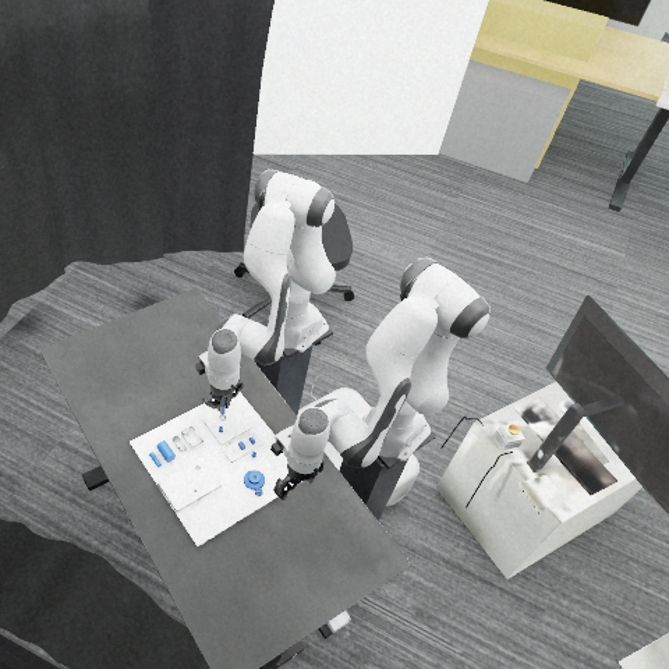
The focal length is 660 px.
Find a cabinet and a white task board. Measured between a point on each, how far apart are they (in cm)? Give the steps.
Cabinet: pixel (468, 487), depth ≈ 254.0 cm
White task board: pixel (198, 473), depth ≈ 190.5 cm
Gap in the image plane ≈ 101.3 cm
Depth gap = 254.0 − 190.5 = 63.5 cm
Distance = √(gap in the image plane² + depth gap²) = √(101.3² + 63.5²) = 119.6 cm
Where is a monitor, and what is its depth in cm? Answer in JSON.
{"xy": [644, 417], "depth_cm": 197.7}
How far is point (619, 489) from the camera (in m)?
2.271
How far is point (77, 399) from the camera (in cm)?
207.1
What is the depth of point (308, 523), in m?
1.846
